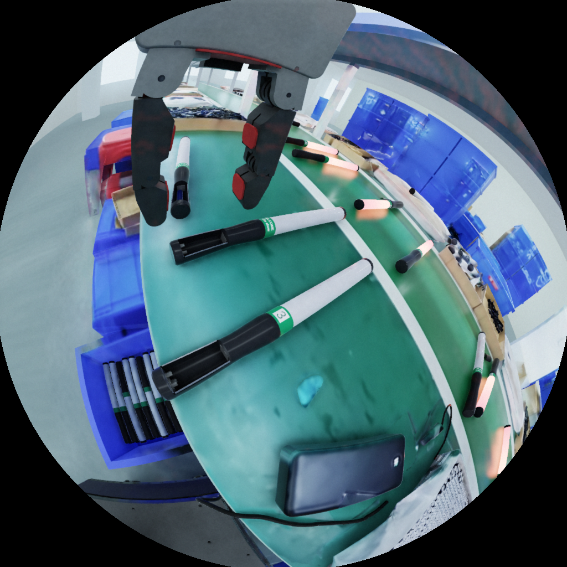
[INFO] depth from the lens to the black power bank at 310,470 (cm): 11.5
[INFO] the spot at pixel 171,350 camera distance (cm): 16.4
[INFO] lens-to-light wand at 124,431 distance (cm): 40.9
